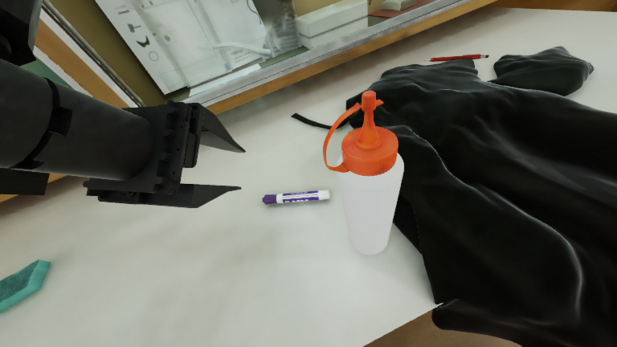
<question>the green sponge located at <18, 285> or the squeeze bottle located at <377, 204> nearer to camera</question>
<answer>squeeze bottle</answer>
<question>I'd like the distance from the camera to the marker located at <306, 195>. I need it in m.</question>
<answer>0.321</answer>
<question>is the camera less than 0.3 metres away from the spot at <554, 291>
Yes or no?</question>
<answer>Yes.</answer>
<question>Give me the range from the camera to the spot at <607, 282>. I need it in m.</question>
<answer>0.179</answer>
